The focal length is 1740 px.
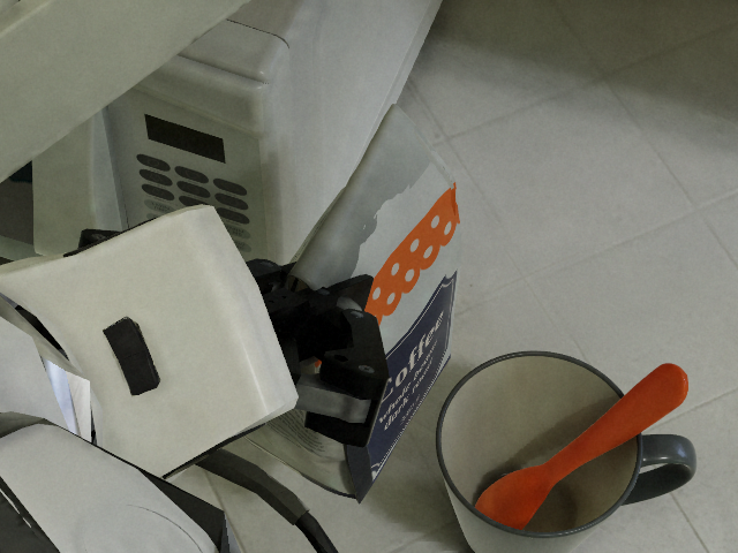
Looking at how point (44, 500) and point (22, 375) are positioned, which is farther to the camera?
point (22, 375)

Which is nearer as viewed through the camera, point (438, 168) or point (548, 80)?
point (438, 168)

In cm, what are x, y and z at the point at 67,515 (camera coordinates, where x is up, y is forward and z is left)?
(-5.4, 39.3, 6.8)

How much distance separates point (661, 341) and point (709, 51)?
21.0cm

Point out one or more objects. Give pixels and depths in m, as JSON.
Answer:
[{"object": "orange spoon", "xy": [520, 487], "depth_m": 0.878}]

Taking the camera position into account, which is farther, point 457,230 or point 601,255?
point 601,255

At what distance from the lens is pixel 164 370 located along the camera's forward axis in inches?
18.57

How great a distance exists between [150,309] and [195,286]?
1.4 centimetres

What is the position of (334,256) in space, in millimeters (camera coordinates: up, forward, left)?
(8, 648, 13)

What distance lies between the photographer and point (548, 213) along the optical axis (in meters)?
1.016

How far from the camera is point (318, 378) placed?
589mm

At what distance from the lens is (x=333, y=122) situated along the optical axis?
0.875 metres

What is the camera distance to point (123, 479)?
0.414 meters

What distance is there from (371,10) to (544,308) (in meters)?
0.208

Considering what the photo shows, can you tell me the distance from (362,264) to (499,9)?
1.492 feet

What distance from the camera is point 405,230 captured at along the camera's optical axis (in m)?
0.693

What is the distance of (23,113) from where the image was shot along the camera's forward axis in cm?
59.9

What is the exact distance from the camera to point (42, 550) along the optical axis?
14.95 inches
